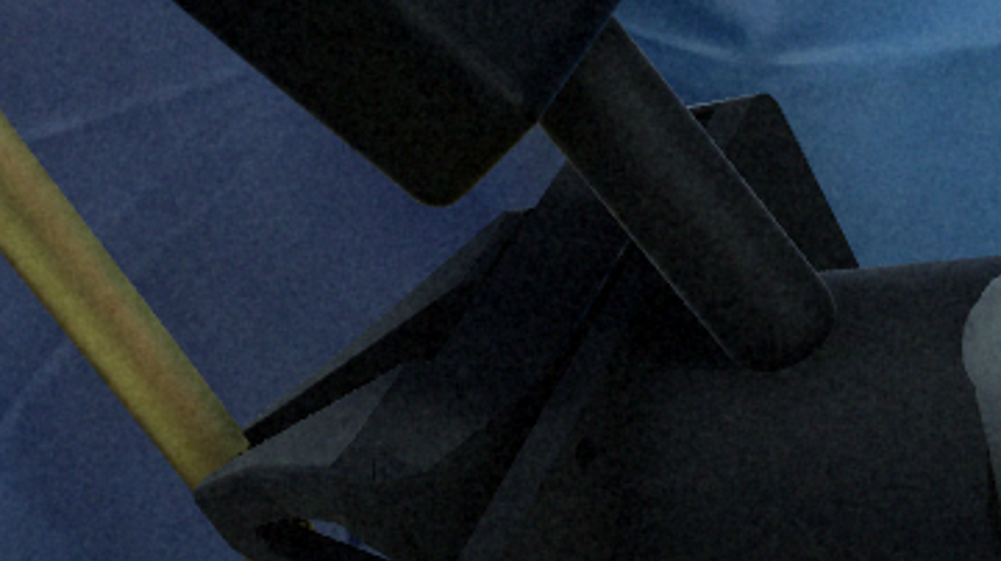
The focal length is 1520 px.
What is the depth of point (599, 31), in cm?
15.9
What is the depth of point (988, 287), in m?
0.165
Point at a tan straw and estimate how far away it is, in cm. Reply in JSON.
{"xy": [90, 315], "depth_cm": 24.3}
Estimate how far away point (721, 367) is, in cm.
17.9
